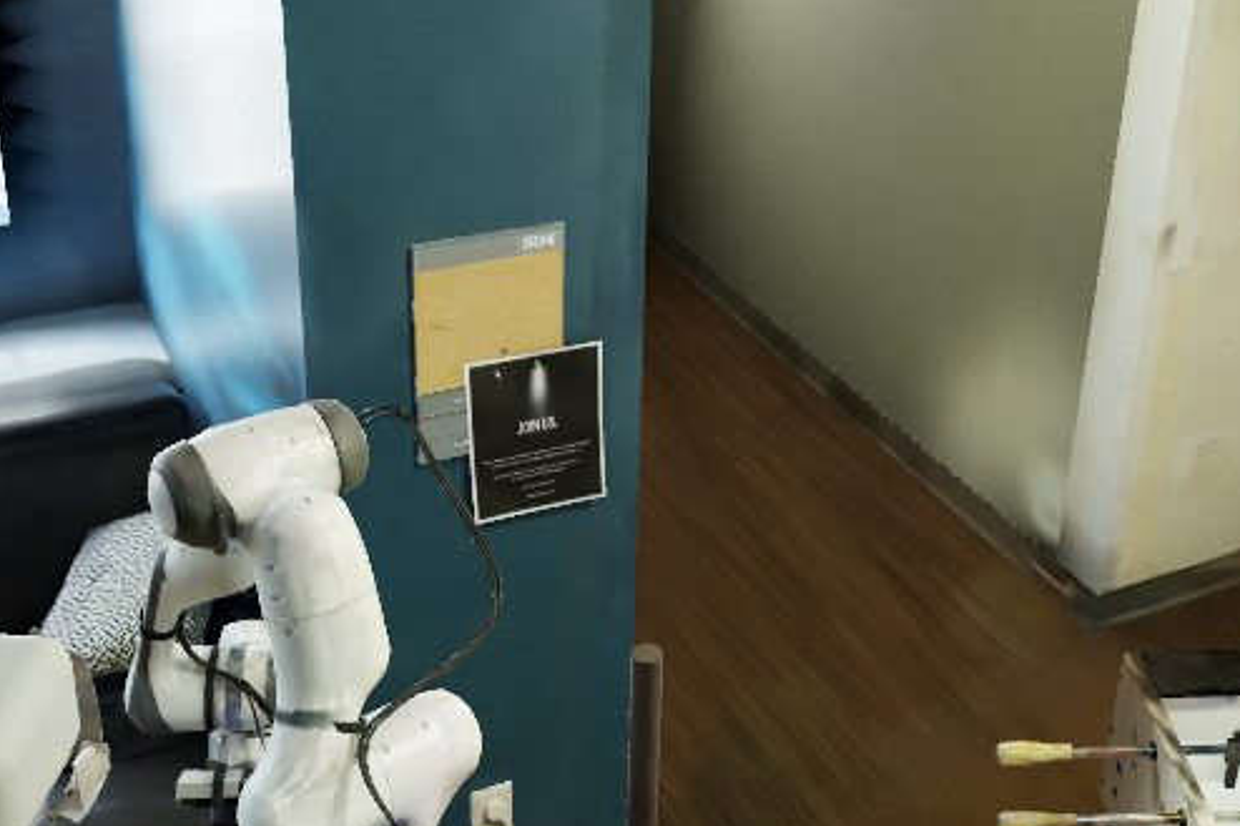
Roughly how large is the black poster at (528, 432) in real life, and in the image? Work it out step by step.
Real size ~ 21.3 cm
Opposite edges: (469, 437), (602, 428)
Size in pixels = sqrt((602 - 469)**2 + (437 - 428)**2) = 133 px
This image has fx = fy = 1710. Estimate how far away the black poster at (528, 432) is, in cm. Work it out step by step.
Depth = focal length * real size / size in pixels = 1710 * 21.3 / 133 = 273.9 cm
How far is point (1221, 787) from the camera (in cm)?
268.6
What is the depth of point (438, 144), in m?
2.405
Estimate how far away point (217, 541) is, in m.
1.668
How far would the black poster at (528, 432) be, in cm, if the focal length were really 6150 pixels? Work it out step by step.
Depth = focal length * real size / size in pixels = 6150 * 21.3 / 133 = 984.9 cm
